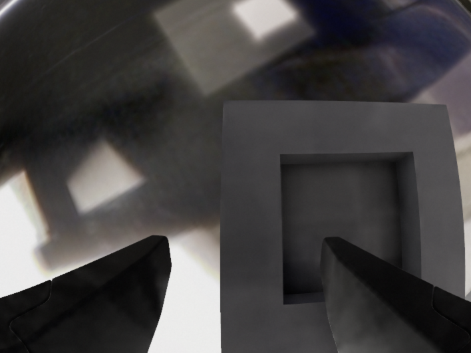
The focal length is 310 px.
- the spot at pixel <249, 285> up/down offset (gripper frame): 0.7 inches down
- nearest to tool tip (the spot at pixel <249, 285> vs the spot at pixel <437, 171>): the spot at pixel <249, 285>
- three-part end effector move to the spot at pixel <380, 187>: 2.1 inches to the right, 0.2 inches up and 1.6 inches forward
